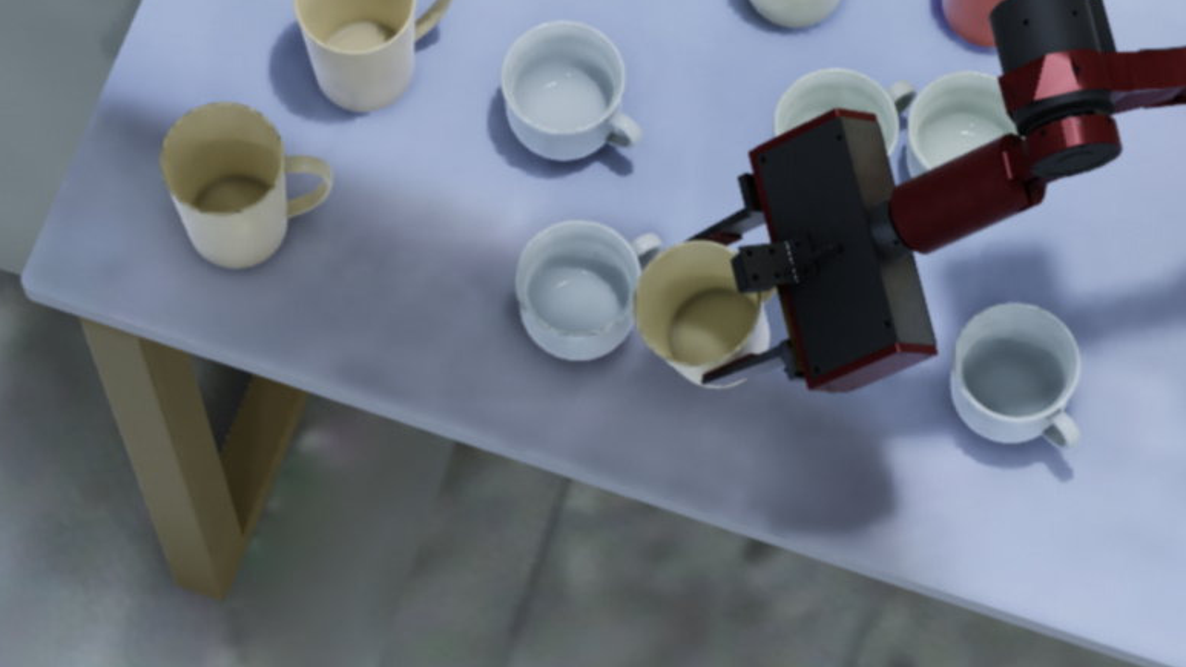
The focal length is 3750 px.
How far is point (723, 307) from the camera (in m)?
2.478
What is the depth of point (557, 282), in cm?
254.9
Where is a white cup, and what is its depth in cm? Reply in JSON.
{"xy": [1034, 356], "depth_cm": 253.0}
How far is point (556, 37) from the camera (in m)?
2.553
